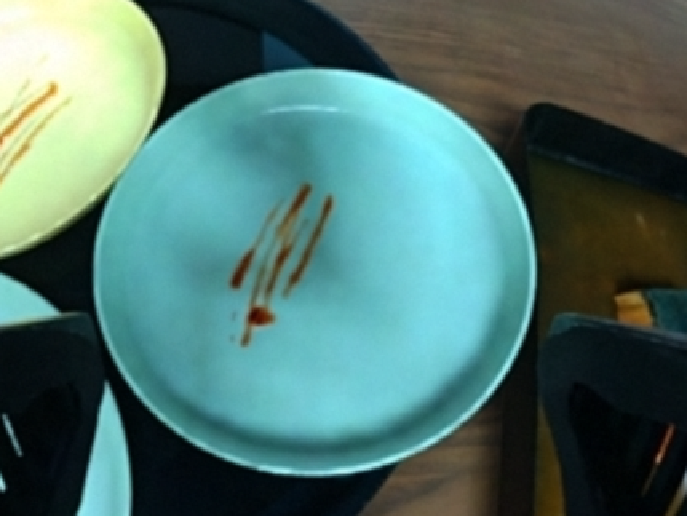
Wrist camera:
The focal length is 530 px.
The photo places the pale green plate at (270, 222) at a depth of 23.4 cm.
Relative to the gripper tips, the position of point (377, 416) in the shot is lower.
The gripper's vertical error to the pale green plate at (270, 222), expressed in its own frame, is 2.8 cm down.
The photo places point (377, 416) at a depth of 20.4 cm.
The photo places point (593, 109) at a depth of 33.2 cm.
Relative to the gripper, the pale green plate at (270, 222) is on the left.
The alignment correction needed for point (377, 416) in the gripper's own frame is 1.7 cm right and 8.9 cm down.
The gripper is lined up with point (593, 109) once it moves 18.0 cm right and 1.8 cm up.
